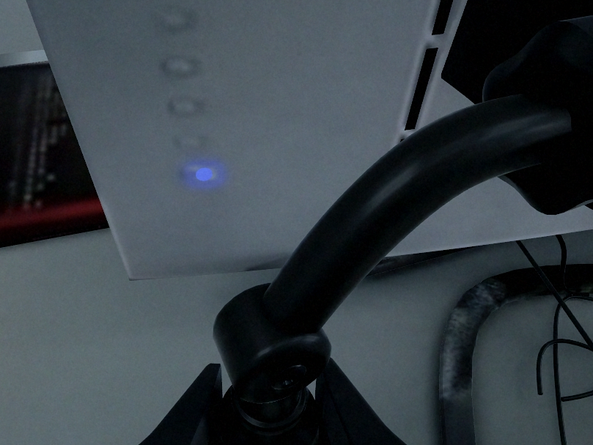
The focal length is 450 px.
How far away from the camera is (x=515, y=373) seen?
270mm

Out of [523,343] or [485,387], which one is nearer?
[485,387]

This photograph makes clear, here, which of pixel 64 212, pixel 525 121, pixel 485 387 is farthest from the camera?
pixel 64 212

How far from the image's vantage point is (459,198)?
0.645 ft

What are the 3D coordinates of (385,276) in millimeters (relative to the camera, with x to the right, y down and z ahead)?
(62, 38, 317)

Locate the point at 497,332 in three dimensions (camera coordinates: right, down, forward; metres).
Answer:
(0.126, 0.069, 0.289)

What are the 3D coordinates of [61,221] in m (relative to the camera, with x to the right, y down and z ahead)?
(-0.177, -0.001, 0.333)

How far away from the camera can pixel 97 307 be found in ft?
0.932

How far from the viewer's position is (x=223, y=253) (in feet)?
0.671

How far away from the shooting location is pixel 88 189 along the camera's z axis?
0.360 meters

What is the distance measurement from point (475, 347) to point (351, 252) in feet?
0.827

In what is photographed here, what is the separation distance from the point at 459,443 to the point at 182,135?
0.659 feet

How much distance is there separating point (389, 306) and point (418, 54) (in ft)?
0.617

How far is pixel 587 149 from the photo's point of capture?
64 mm

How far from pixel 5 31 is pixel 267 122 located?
1.474 meters

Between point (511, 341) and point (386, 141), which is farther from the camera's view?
point (511, 341)

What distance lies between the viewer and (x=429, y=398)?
255 millimetres

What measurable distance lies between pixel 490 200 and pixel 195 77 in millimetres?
134

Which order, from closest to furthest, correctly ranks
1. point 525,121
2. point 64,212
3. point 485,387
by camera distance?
1. point 525,121
2. point 485,387
3. point 64,212

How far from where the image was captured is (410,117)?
0.162m

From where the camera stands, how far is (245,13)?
0.428ft

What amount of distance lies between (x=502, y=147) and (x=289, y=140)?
0.355 feet
